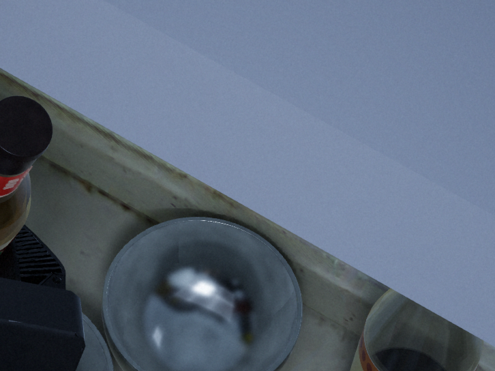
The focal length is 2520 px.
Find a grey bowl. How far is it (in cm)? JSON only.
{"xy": [202, 290], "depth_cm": 145.0}
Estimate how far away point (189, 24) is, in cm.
56.1
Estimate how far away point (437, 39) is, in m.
0.564
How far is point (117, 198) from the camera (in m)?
1.489
